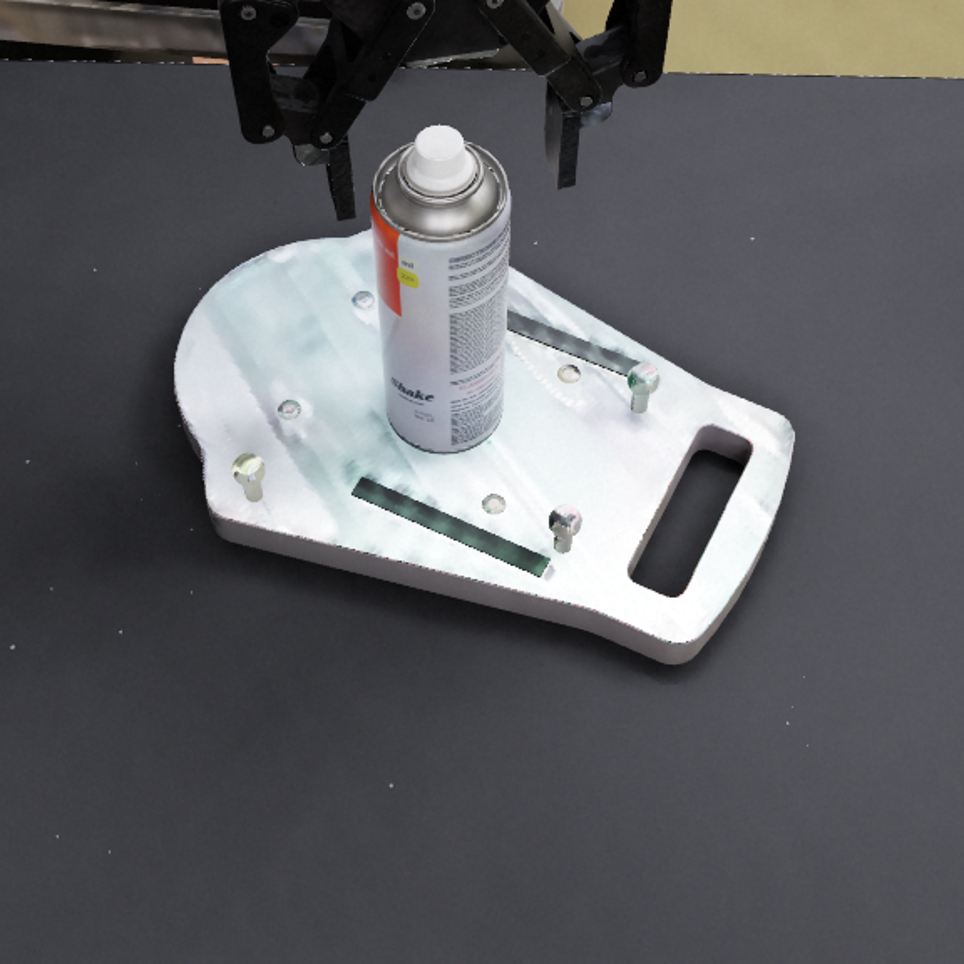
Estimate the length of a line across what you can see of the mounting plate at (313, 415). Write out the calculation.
Real size ≈ 27.8 cm
Edges: (177, 350), (774, 517)
Size in the image = √((774 - 177)² + (517 - 350)²) = 620 px
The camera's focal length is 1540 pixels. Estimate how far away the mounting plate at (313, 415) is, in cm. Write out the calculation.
Depth = focal length × real size / size in the image = 1540 × 27.8 / 620 = 69.1 cm
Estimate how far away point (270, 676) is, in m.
0.641
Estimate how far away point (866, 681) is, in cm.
63.6
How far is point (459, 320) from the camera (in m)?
0.593
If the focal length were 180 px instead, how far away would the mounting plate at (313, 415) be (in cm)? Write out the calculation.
Depth = focal length × real size / size in the image = 180 × 27.8 / 620 = 8.1 cm
